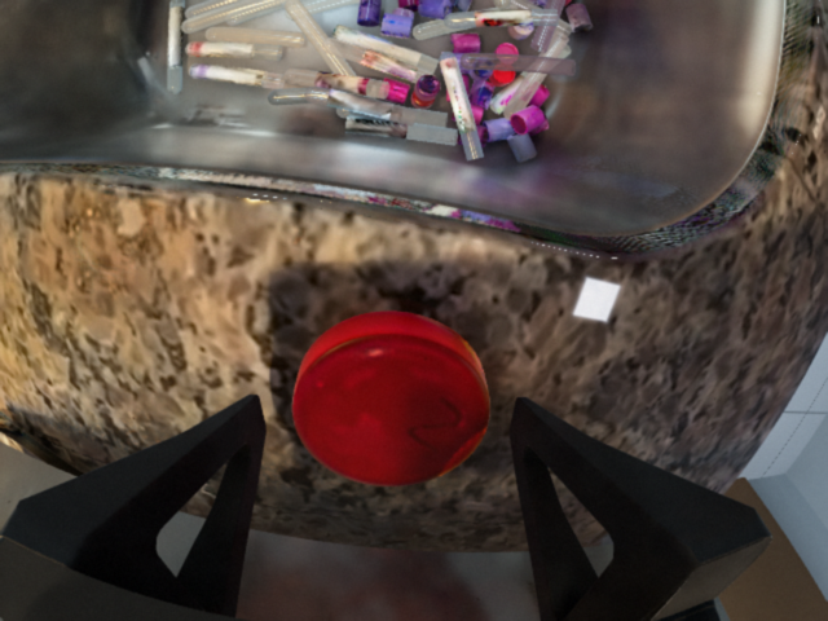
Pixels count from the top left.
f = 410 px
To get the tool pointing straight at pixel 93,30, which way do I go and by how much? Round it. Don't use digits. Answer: twenty-one centimetres to the left / seventeen centimetres up
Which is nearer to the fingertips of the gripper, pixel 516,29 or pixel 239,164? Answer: pixel 239,164
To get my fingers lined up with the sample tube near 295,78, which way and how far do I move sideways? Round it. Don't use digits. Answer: seven centimetres to the left
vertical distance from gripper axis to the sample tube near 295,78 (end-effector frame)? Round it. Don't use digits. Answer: eleven centimetres up
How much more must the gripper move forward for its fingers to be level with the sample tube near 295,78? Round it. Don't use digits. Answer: twenty centimetres
